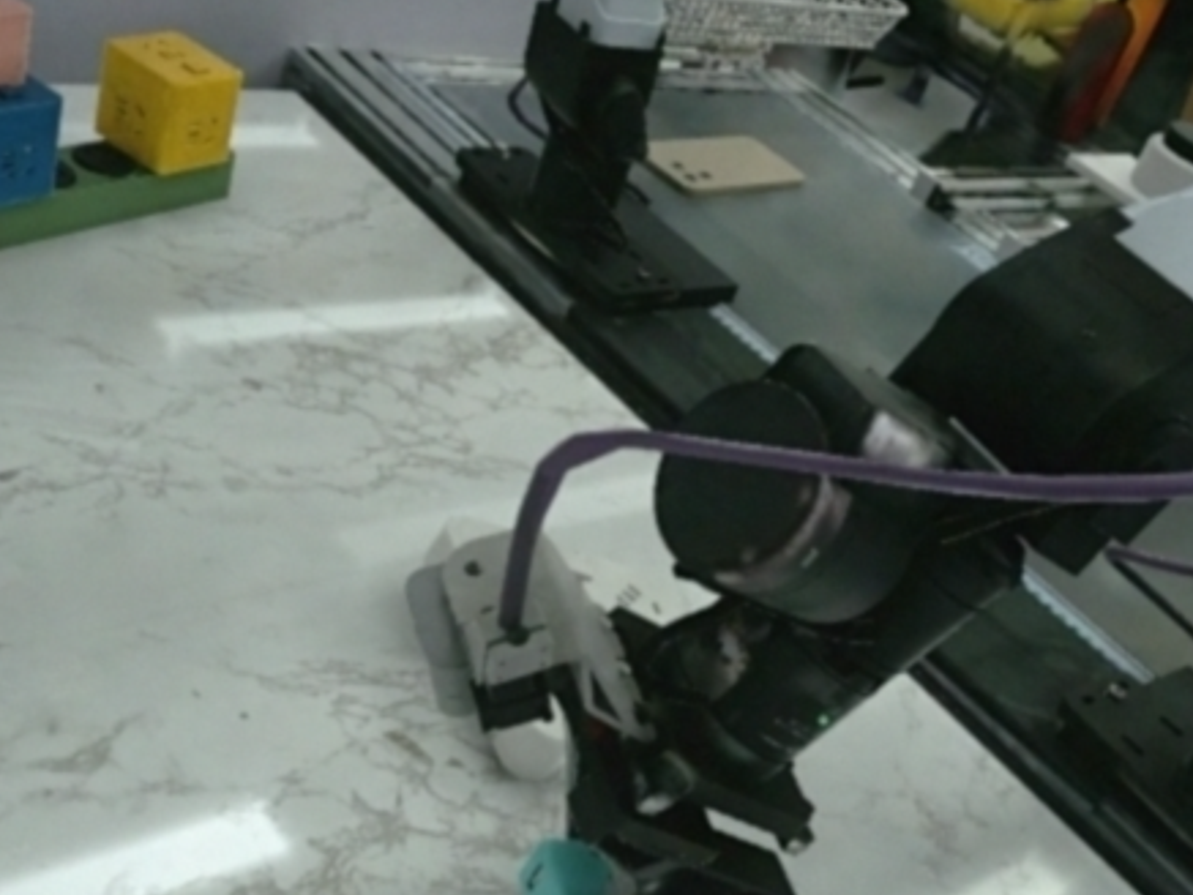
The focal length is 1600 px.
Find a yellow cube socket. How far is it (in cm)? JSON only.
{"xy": [189, 105], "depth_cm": 95.7}
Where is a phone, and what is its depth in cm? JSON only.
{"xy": [749, 167], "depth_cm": 137.0}
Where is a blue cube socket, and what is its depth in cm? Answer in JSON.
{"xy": [12, 137], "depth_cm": 86.0}
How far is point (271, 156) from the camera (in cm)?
111.4
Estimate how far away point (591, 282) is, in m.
1.08
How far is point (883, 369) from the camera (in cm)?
117.5
